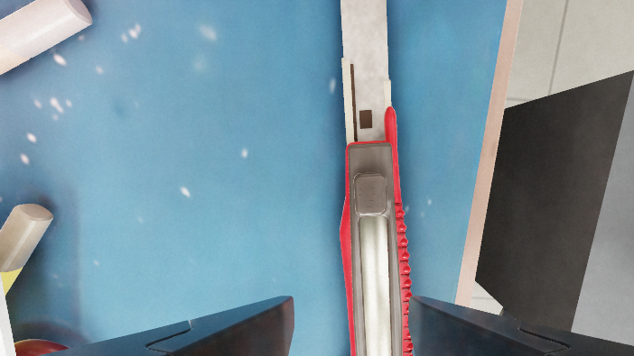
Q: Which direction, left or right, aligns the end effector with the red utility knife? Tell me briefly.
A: From what I can see, right.
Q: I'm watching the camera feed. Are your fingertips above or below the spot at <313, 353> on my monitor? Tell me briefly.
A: The fingertips appear above the spot at <313, 353> in the photo.
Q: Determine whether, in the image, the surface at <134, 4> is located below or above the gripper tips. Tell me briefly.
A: In the image, the surface at <134, 4> is above the gripper tips.
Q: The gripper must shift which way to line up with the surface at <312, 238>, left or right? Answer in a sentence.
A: For the surface at <312, 238>, it's left.
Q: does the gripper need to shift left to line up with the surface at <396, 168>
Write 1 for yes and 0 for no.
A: 0
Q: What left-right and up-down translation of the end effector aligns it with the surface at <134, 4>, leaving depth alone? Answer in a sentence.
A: That's 8 cm to the left and 10 cm up.
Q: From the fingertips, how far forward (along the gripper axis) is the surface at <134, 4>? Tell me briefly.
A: Still 5 cm.
